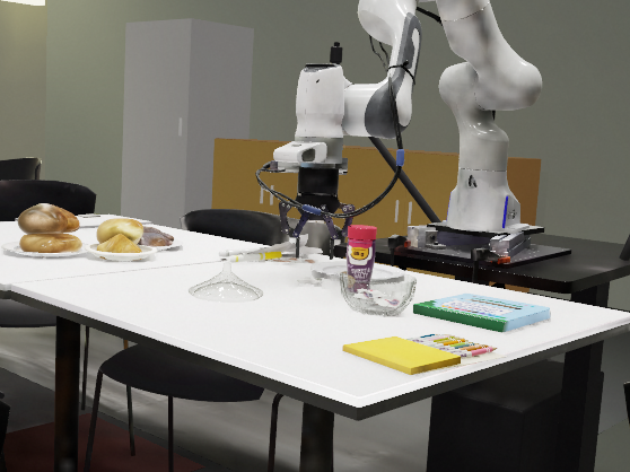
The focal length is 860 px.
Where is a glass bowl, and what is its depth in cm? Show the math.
Location: (383, 299)
Edge pixels: (341, 290), (414, 295)
Size in the image = √((414 − 341)² + (295 − 290)²) = 73 px
Actual size ≈ 11.5 cm
Depth = focal length × actual size / size in the image = 860 × 11.5 / 73 = 135.5 cm
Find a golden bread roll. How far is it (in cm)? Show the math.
Location: (105, 234)
Edge pixels: (97, 230), (143, 231)
Size in the image = √((143 − 97)² + (231 − 230)²) = 46 px
Actual size ≈ 10.0 cm
Depth = focal length × actual size / size in the image = 860 × 10.0 / 46 = 187.0 cm
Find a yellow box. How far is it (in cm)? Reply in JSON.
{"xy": [388, 348], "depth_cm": 111.6}
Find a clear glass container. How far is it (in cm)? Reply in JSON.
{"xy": [229, 286], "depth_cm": 141.5}
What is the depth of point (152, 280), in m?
1.550
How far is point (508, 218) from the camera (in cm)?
200.7
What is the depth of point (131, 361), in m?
2.037
